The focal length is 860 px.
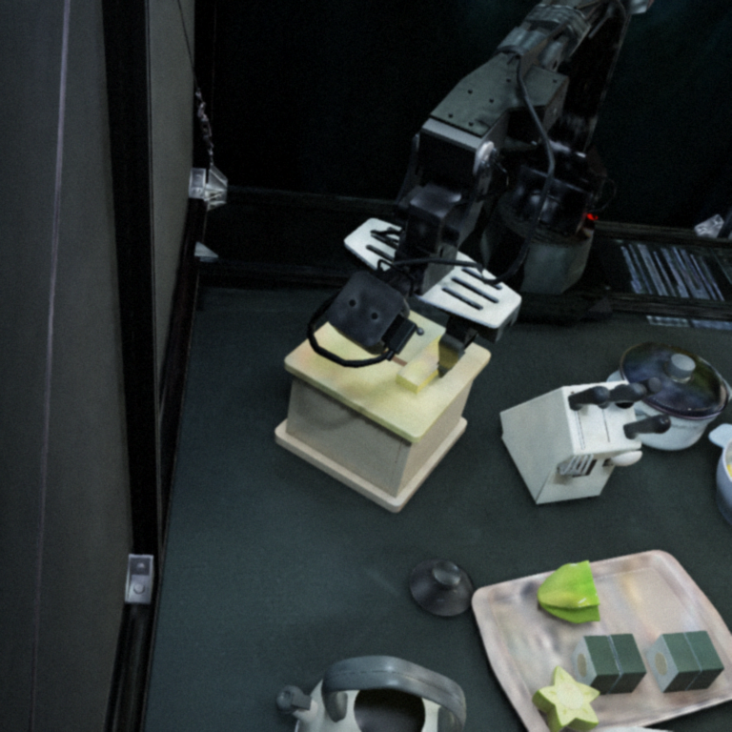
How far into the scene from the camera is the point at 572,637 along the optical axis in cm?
75.5

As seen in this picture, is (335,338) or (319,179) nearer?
(335,338)

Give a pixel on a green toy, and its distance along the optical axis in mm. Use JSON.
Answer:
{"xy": [570, 595], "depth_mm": 743}

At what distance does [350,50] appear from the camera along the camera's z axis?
3.479 feet

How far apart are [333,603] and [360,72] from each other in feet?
2.188

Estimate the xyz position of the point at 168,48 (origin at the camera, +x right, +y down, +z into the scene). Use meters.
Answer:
(-0.172, -0.276, 0.751)

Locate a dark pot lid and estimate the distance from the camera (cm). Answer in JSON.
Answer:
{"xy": [681, 387], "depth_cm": 91.4}

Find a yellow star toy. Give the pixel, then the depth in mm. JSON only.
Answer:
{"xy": [563, 690], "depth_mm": 682}

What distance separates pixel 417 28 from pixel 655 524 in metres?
0.647

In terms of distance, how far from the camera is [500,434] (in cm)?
92.9

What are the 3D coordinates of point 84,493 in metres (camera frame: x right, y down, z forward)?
(-0.151, 0.068, 0.464)

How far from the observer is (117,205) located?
0.477 m

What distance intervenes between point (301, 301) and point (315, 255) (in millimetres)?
98

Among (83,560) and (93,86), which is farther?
(83,560)

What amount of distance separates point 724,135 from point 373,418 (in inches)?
29.10

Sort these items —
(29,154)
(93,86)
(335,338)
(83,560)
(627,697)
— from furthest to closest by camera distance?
(335,338) → (627,697) → (83,560) → (93,86) → (29,154)

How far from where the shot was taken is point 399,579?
0.776 metres

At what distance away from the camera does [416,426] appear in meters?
0.765

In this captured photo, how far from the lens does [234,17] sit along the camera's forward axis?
1.028 m

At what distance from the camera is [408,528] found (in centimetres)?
81.9
